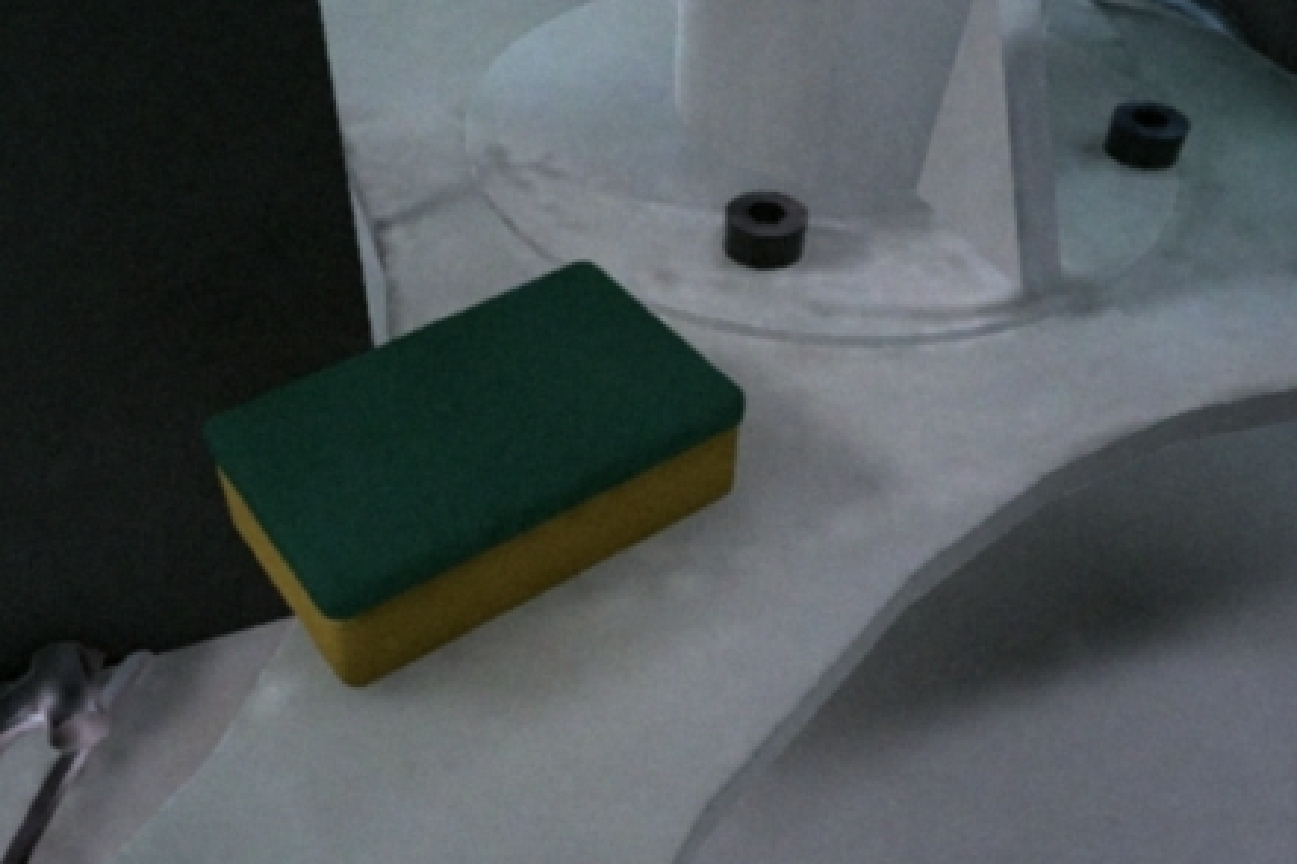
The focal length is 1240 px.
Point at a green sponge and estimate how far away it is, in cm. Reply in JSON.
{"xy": [561, 384], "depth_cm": 27.8}
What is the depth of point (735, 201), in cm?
36.2
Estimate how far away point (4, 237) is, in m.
0.277
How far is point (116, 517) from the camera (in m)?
0.339
